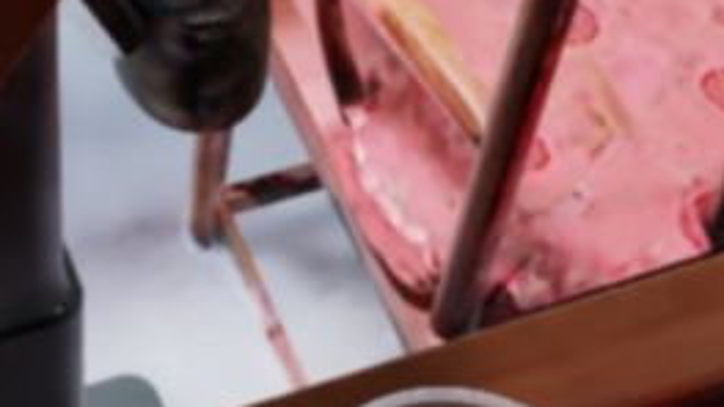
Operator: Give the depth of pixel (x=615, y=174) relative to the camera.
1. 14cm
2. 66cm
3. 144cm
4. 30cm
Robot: 3
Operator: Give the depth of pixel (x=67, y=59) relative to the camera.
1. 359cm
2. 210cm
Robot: 2
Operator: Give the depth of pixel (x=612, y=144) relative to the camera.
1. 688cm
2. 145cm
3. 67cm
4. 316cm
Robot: 2
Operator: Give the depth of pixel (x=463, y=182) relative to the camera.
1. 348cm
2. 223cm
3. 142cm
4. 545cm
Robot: 3
